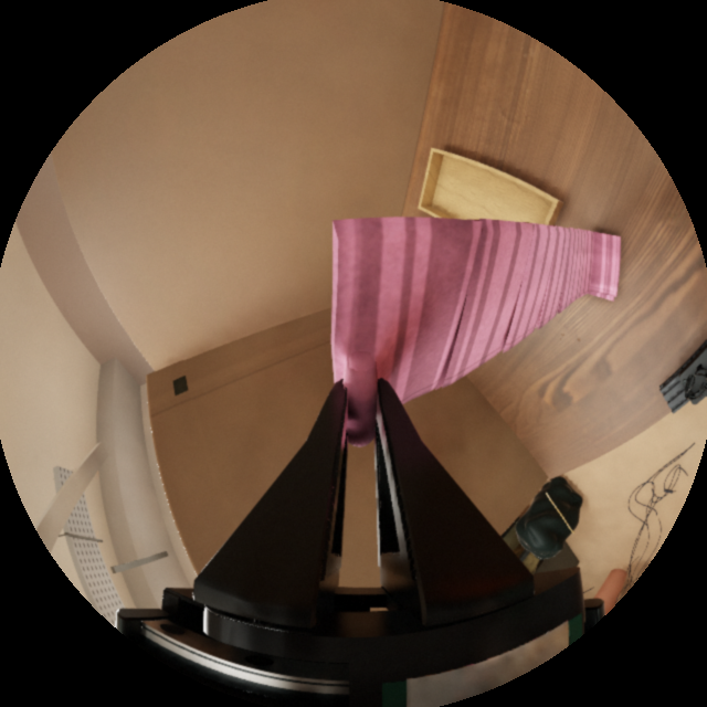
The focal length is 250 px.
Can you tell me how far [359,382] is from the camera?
8.1cm

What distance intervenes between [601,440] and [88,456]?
1854mm

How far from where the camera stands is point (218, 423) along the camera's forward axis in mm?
504

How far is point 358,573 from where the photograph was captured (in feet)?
1.128

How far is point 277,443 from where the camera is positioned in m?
0.498

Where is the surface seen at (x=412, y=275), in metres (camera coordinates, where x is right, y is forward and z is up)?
(0.021, 0.084, 0.028)

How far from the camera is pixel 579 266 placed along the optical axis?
225mm

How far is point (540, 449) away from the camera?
488mm

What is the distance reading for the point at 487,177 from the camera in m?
0.368

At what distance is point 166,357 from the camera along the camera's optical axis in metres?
0.549

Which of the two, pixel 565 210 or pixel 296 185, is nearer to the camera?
pixel 565 210

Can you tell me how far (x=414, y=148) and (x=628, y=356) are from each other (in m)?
0.655

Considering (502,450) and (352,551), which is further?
(502,450)

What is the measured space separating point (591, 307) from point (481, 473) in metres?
0.429

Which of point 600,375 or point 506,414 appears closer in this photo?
point 600,375

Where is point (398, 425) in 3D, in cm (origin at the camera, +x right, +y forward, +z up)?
(1.2, 6.5, -2.0)

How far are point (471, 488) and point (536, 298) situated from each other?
475mm
